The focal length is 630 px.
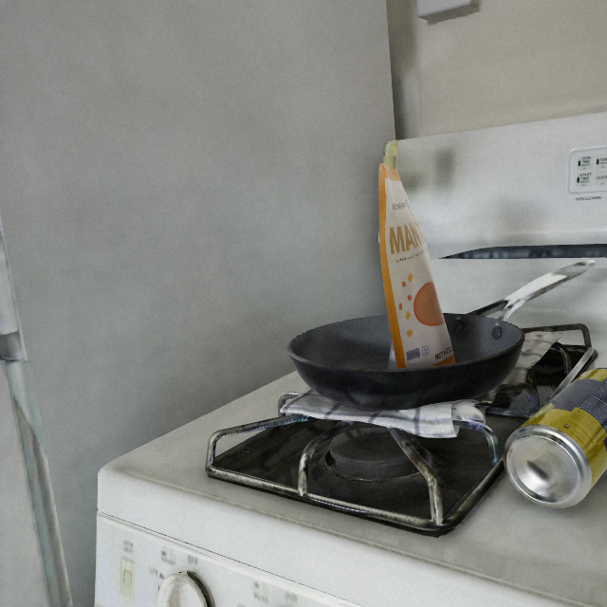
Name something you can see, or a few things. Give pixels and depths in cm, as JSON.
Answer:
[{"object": "grate", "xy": [434, 496], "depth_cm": 40.1}, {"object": "black frying pan", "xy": [361, 374], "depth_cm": 47.4}]

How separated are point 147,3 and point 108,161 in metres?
0.16

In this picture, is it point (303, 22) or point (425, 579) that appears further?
point (303, 22)

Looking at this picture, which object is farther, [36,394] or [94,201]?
[94,201]

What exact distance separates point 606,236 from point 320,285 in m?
0.35

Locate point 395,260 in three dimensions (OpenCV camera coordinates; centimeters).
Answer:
(7.4, -3.5, 51.2)

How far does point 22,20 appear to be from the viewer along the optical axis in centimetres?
49.9

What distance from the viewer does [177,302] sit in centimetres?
64.0

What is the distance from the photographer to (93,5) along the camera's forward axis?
55.0cm

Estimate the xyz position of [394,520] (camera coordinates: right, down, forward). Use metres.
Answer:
(0.060, 0.144, 0.419)

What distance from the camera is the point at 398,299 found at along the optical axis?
0.51 meters

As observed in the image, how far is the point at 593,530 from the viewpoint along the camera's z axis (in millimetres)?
387

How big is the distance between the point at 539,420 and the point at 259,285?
0.40m

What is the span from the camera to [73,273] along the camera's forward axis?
21.34 inches

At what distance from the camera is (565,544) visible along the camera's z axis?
1.235ft

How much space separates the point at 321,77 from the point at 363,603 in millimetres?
663

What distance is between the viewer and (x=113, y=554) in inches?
20.14

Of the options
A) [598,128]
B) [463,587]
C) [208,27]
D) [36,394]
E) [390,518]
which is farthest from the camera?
[598,128]
